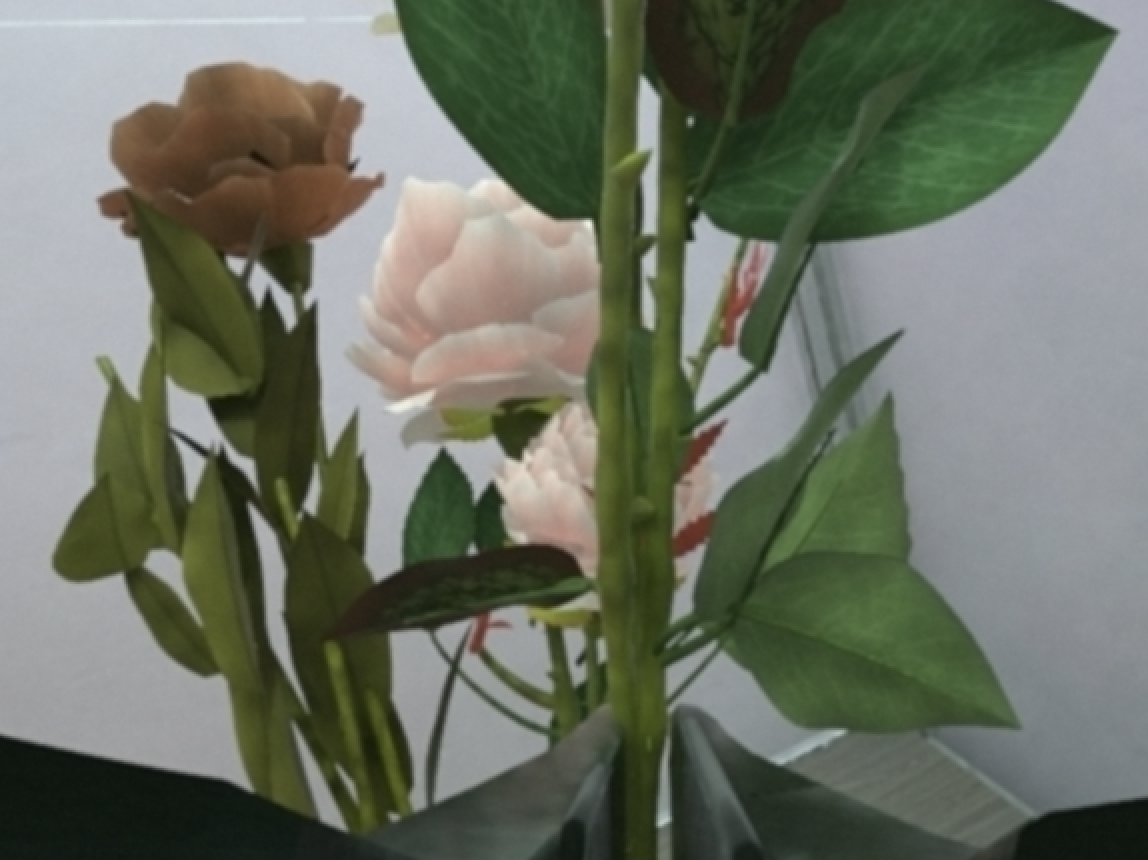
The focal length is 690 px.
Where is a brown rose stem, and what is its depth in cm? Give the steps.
Position in the image: (289, 163)
Endpoints: (204, 66), (236, 741)
Size in pixels = √((236 - 204)² + (741 - 66)²) = 676 px
Actual size ≈ 13.5 cm
Distance = focal length · actual size / size in pixels = 690 · 13.5 / 676 = 13.8 cm
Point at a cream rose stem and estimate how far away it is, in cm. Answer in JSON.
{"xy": [813, 11], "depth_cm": 7.4}
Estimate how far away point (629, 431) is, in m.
0.088
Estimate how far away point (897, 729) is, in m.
0.082
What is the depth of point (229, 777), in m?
0.420
